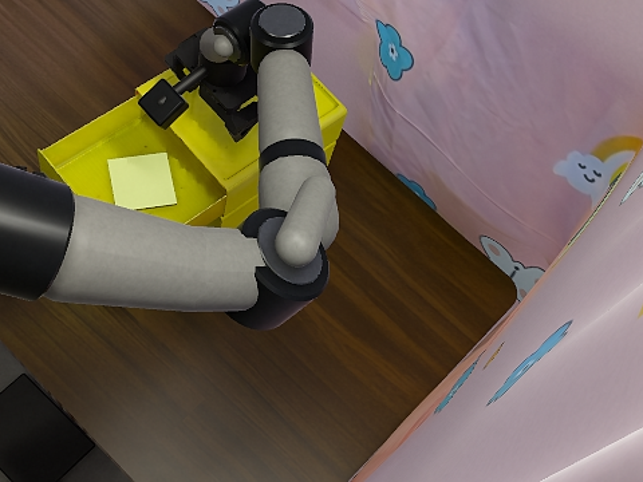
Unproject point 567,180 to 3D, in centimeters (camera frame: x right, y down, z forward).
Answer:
(31.0, -7.7, 117.9)

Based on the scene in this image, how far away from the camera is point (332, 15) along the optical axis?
1324 millimetres

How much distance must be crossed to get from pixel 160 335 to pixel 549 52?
626mm

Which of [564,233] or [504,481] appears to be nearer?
[504,481]

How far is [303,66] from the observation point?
0.91 metres

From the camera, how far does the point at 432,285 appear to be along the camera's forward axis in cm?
137.4

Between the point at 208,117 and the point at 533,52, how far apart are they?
15.98 inches

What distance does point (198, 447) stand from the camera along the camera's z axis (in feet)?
3.97

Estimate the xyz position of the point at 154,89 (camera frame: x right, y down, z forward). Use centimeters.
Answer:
(-18.9, -17.2, 104.3)

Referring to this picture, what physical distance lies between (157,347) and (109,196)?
22.4 cm

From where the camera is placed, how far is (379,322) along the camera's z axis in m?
1.33

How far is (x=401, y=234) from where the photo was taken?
140.3cm

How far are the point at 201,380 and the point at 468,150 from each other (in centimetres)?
47.5

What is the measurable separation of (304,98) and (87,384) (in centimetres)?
55.5

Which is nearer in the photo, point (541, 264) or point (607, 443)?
point (607, 443)

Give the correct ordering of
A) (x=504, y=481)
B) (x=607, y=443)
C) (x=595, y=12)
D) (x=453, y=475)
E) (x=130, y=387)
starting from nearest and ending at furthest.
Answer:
(x=607, y=443), (x=504, y=481), (x=453, y=475), (x=595, y=12), (x=130, y=387)

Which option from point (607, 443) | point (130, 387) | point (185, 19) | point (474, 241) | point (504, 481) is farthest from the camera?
point (185, 19)

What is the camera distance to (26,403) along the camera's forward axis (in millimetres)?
1716

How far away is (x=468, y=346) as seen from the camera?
1.34 m

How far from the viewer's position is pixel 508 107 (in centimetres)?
116.6

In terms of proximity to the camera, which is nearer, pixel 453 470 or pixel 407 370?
pixel 453 470

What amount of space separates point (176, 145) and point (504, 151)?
0.43 meters

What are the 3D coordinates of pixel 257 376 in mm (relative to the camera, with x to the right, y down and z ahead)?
(-87, 186, 1266)
